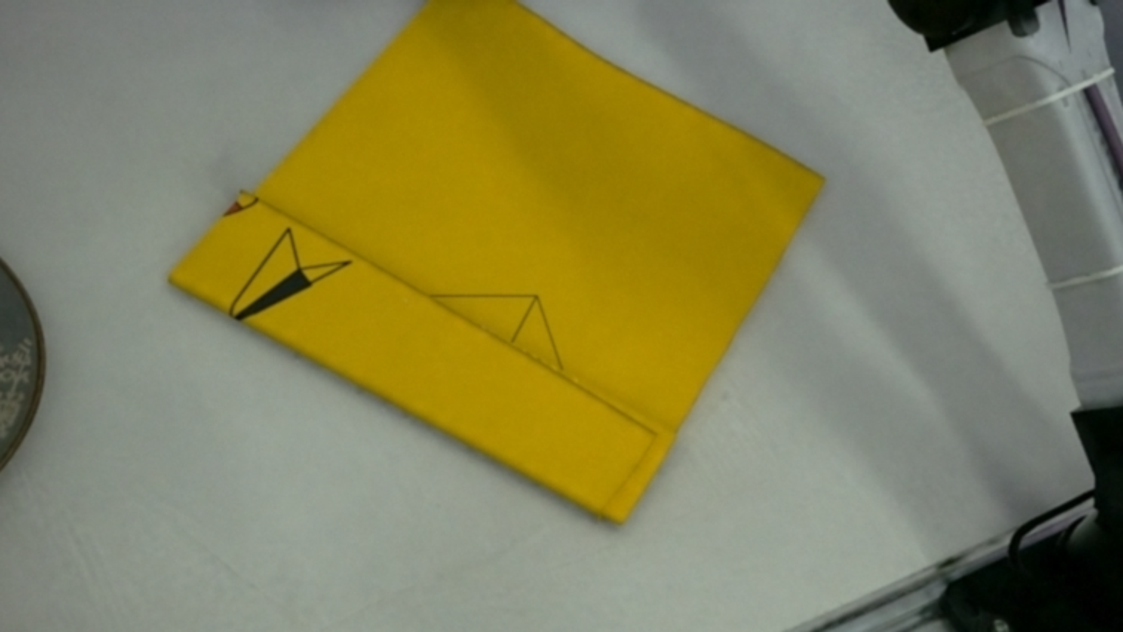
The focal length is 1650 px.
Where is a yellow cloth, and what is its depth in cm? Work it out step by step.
Pixel: (453, 245)
Opposite edges: (314, 126), (722, 357)
Apparent size = sqrt((722 - 314)**2 + (357 - 126)**2) = 469 px
Real size ~ 27.5 cm
Depth = focal length * real size / apparent size = 1650 * 27.5 / 469 = 96.7 cm
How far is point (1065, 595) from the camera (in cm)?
89.2
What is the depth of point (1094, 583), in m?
0.88
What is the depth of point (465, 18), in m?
1.05
